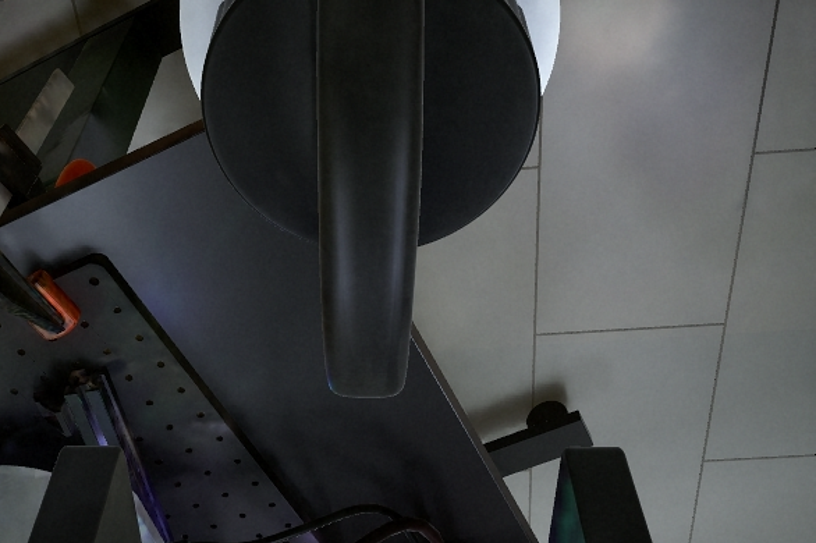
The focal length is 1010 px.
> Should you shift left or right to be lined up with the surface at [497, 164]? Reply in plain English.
Right, that's it.
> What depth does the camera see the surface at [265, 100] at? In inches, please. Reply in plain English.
About 7.9in.
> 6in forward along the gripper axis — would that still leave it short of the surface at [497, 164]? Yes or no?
no
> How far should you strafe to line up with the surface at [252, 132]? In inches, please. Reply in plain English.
From here, 0.8in left.
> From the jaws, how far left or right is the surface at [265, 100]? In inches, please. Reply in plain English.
I'd say 0.7in left.
